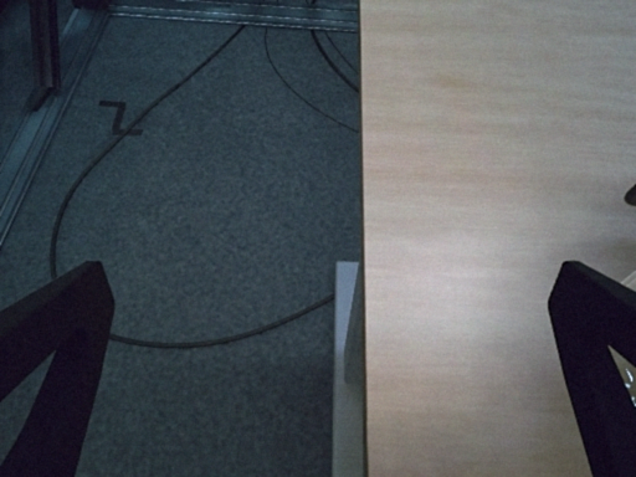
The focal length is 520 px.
Query: Order point (614, 177) and point (468, 4) by distance to the camera: which is closest?
Result: point (614, 177)
Query: Can you tell if point (61, 10) is closer to the camera than point (159, 355)?
Result: no
Query: Tell me which of point (511, 367) and point (490, 147) sits nearer to the lens.
Result: point (511, 367)
Query: i need the depth for point (542, 395)
[meters] Round it. Just the number.
Result: 0.18
